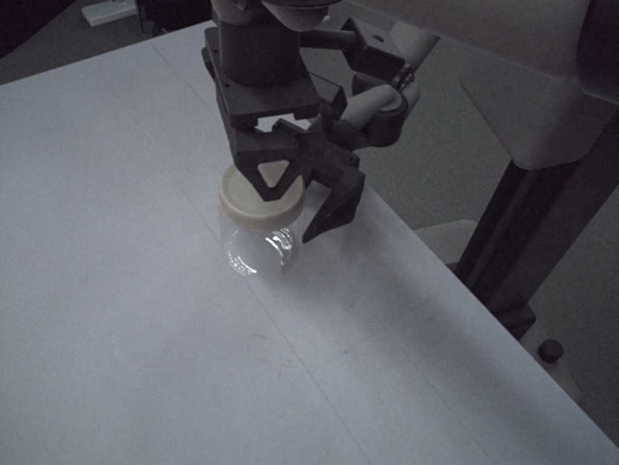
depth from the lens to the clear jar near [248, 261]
56.1 centimeters
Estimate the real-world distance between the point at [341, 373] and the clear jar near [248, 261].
14.1 centimeters
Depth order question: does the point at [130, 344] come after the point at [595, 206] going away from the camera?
no
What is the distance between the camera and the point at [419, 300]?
59.4 centimeters
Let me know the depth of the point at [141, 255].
60.1 centimeters
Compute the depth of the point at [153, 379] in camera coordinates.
52.2 centimeters
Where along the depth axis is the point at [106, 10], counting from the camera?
191.3 centimeters
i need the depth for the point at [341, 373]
54.0 centimeters
